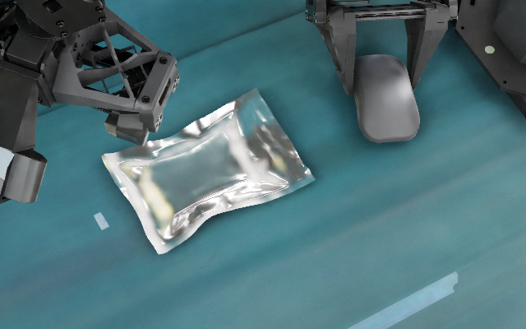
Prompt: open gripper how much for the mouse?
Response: It measures about 6.0 cm.

